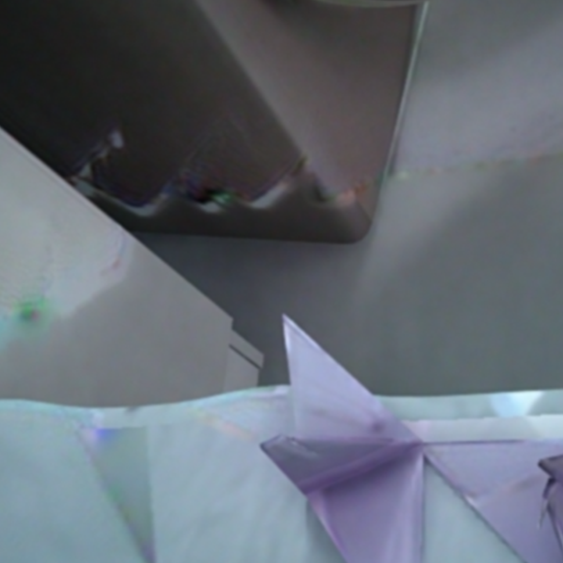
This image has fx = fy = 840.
Please report how much more distance separates the camera from the point at (x=246, y=250) than from the point at (x=314, y=358). Answer in inches. 26.0 inches
Find the distance between the point at (x=487, y=556) and the camera. Answer in inches. 10.4 inches
please estimate depth for the point at (x=451, y=31)
Answer in inches. 39.0 inches
Given the point at (x=90, y=42) and the point at (x=147, y=415), return the one closer to the camera. The point at (x=147, y=415)
